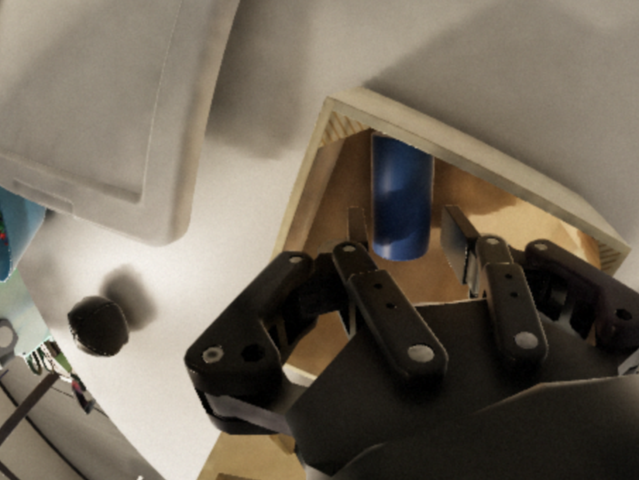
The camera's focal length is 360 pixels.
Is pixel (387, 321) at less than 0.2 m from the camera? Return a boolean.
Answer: True
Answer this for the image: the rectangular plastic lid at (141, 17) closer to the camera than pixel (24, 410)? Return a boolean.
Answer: True
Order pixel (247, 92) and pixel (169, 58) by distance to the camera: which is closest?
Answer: Pixel (169, 58)
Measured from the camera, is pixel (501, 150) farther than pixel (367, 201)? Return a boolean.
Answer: False
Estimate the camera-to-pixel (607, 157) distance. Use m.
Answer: 0.142 m
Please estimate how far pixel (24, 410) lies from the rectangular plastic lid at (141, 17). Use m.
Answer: 0.972 m
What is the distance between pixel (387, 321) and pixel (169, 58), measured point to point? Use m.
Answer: 0.142 m
